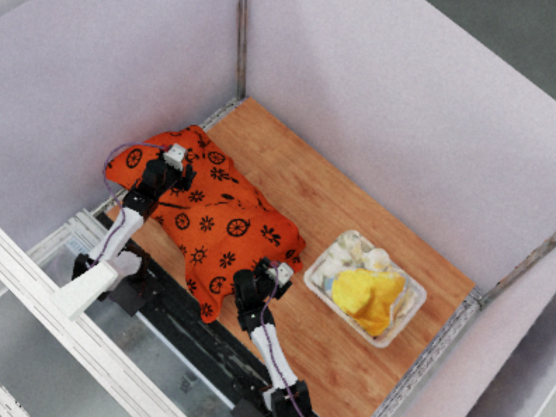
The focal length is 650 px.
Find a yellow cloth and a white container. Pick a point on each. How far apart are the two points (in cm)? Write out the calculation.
Yellow cloth: pixel (369, 299), depth ≈ 202.4 cm
White container: pixel (308, 281), depth ≈ 206.8 cm
Offset in the image plane ≈ 20.1 cm
Depth offset = 206.8 - 202.4 = 4.4 cm
Straight-line distance = sqrt(offset in the image plane^2 + depth offset^2) = sqrt(20.1^2 + 4.4^2) = 20.6 cm
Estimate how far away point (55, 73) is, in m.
1.64
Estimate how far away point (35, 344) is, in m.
1.97
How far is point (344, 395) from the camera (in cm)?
202.3
